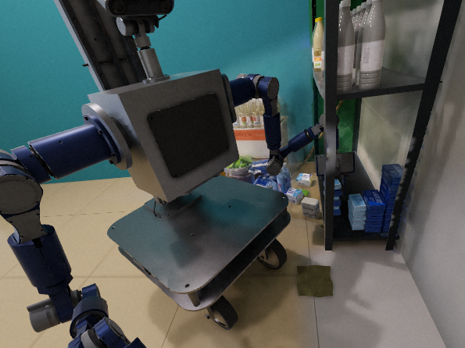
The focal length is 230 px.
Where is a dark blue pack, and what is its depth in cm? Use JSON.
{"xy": [375, 198], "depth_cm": 98.8}
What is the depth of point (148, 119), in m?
0.511
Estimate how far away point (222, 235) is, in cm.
75.4
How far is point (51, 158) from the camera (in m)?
0.442
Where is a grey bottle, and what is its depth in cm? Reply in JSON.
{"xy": [378, 29], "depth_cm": 61.6}
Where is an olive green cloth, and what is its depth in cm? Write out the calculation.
Position in the image: (318, 276)
Endpoints: (296, 280), (332, 280)
Size in pixels = 332 − 296 = 36 px
Actual size ≈ 14.4 cm
Distance from the camera = focal length × actual size ÷ size in pixels = 230 × 14.4 ÷ 36 = 92.0 cm
